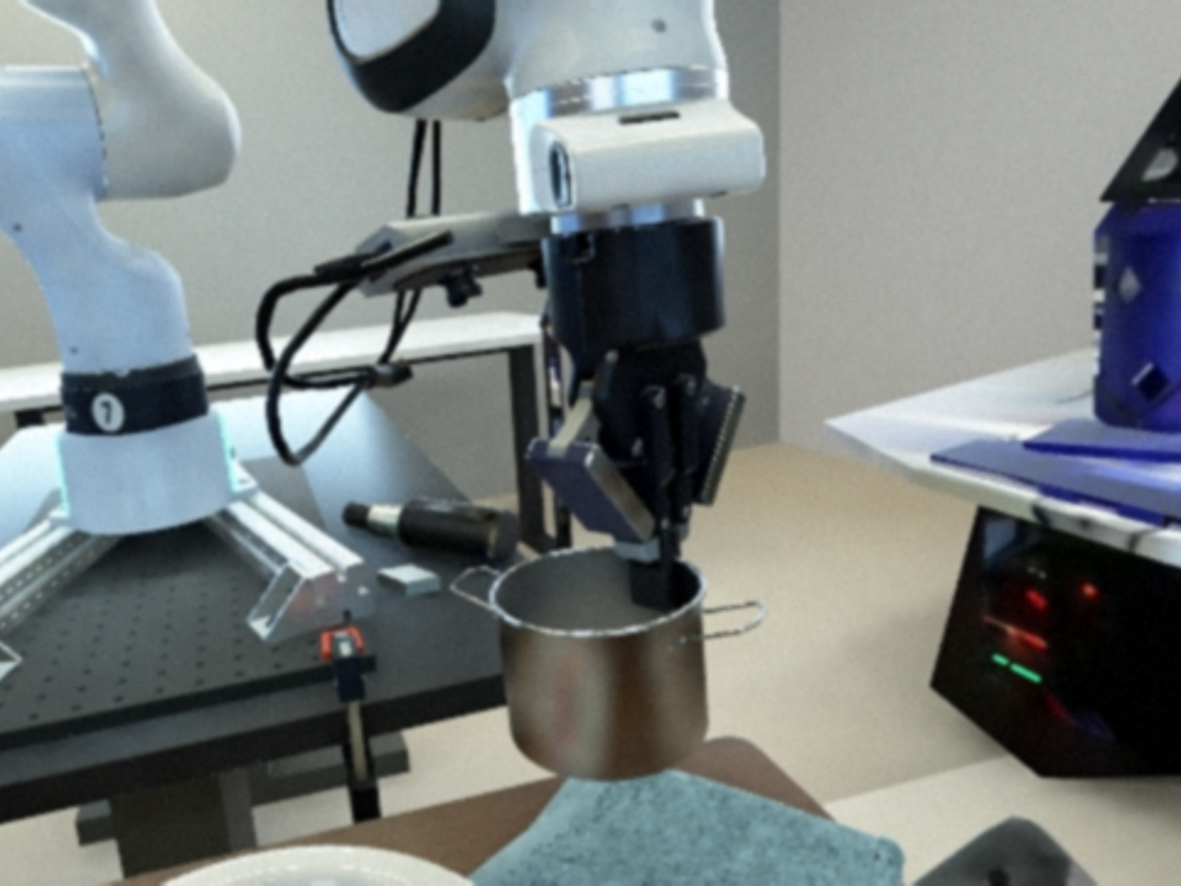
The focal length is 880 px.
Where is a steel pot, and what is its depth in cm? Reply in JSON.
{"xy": [594, 695], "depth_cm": 34.5}
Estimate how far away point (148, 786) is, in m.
0.53
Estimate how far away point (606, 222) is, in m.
0.35
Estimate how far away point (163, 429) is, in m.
0.77
